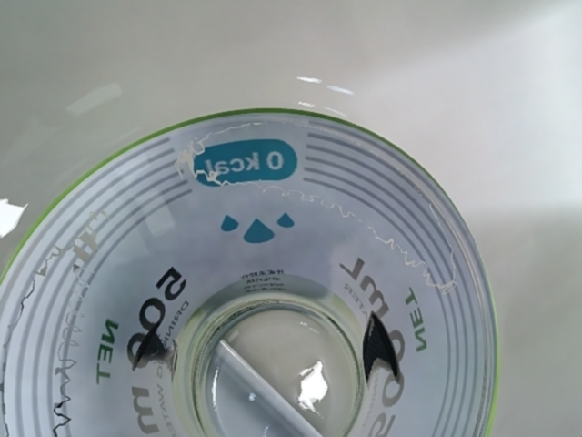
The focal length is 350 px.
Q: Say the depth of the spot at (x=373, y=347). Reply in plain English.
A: 3.8 in or so.
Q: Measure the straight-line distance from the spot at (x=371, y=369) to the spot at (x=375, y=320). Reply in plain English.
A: 0.7 in
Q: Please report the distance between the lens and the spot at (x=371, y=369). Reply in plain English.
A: About 3.9 in.
